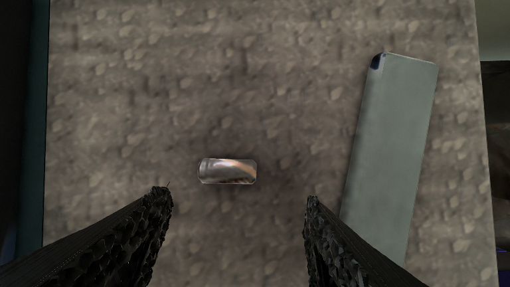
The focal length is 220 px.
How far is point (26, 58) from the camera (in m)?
0.153
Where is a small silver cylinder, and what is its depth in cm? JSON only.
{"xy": [234, 169], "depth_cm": 13.8}
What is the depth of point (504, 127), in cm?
100.4
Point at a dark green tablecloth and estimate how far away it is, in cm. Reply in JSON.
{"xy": [28, 238], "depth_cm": 14.9}
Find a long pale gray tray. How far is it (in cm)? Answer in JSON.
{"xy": [408, 94], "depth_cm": 14.6}
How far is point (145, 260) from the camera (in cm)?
7.9
